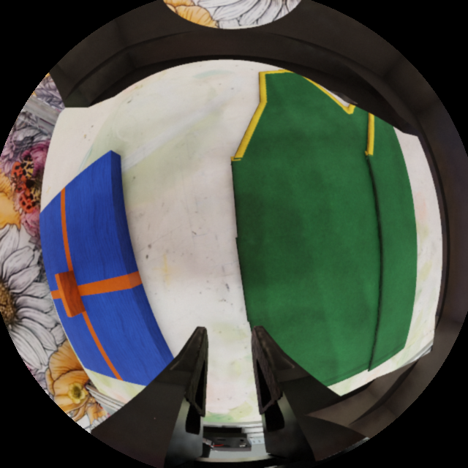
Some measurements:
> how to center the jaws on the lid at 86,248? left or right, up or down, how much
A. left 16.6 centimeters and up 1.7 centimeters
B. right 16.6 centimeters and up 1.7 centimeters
A
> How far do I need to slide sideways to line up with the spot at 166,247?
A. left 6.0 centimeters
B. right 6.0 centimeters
A
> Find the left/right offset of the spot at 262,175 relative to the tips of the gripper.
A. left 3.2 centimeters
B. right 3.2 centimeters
B
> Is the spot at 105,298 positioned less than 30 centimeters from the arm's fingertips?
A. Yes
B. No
A
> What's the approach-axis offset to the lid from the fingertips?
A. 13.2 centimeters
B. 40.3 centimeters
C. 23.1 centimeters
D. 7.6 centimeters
D
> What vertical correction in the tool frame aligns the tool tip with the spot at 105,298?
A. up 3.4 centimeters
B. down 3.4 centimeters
B
